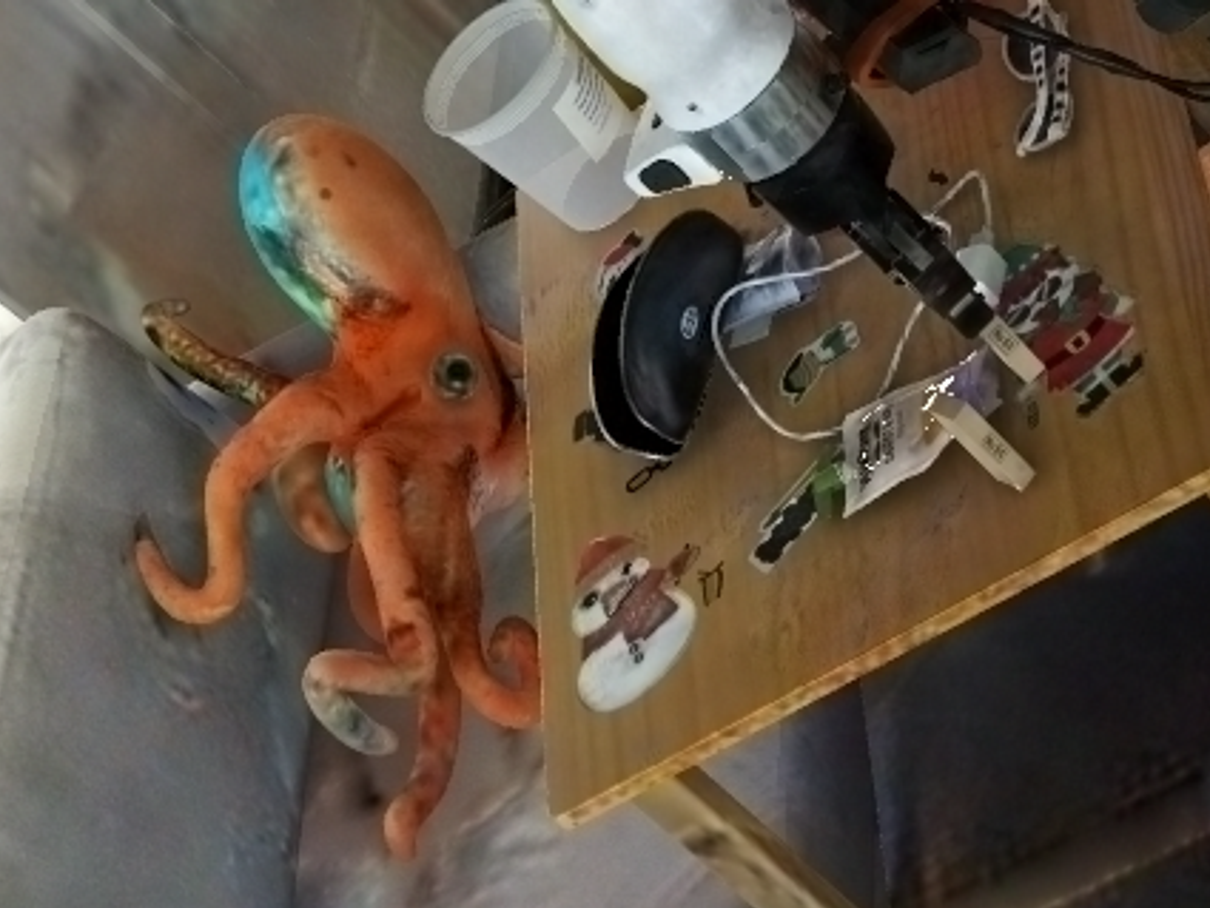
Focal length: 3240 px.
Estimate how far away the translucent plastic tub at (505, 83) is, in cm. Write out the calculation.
True size ≈ 17.2 cm
Edges: (458, 34), (631, 207)
Apparent size = √((631 − 458)² + (207 − 34)²) = 245 px
Depth = focal length × true size ÷ apparent size = 3240 × 17.2 ÷ 245 = 227.5 cm
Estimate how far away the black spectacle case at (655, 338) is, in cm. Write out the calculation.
True size ≈ 16.4 cm
Edges: (623, 450), (694, 208)
Apparent size = √((694 − 623)² + (450 − 208)²) = 252 px
Depth = focal length × true size ÷ apparent size = 3240 × 16.4 ÷ 252 = 210.9 cm
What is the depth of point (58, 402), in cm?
305.6
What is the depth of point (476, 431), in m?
3.023
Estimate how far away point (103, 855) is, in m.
2.857
